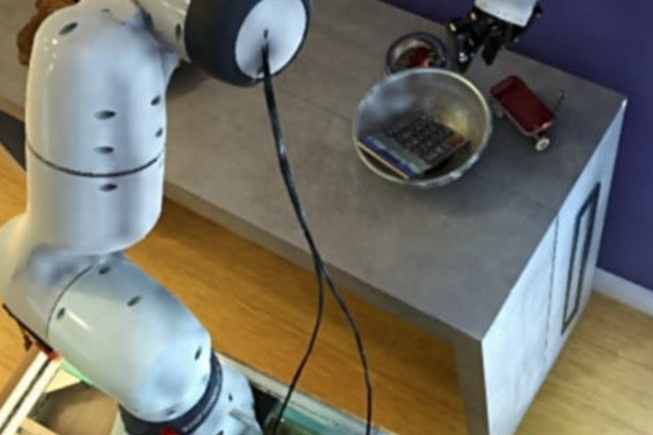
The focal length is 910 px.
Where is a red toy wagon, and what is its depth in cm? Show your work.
Position in the image: (522, 102)
Edge pixels: (493, 98), (553, 121)
Size in the image = sqrt((553 - 493)**2 + (121 - 98)**2) = 64 px
Real size ~ 9.8 cm
Depth = focal length * real size / size in the image = 910 * 9.8 / 64 = 139.3 cm
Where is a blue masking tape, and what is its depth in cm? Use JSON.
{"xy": [420, 36], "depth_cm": 141.5}
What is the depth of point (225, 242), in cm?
223.0
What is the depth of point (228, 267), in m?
2.20
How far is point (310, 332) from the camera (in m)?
2.09
